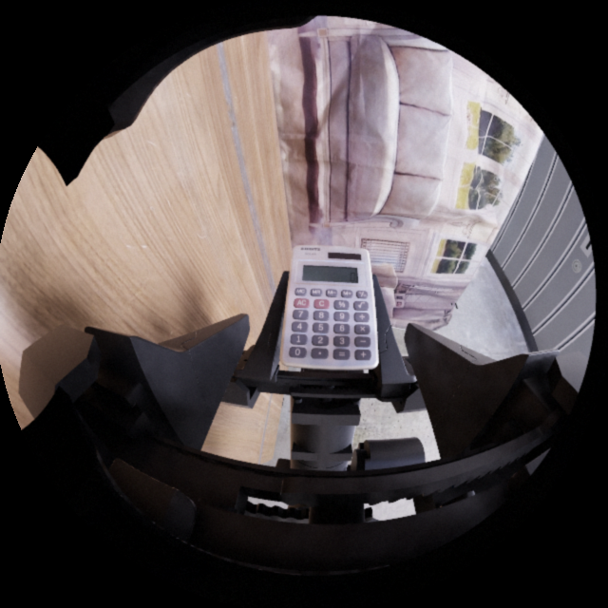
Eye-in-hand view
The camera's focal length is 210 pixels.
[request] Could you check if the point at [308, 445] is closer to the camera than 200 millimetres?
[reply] yes
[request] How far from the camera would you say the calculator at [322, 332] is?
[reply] 122 millimetres
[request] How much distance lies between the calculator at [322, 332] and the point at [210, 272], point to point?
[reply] 206 millimetres
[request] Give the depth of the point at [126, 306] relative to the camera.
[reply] 133 millimetres
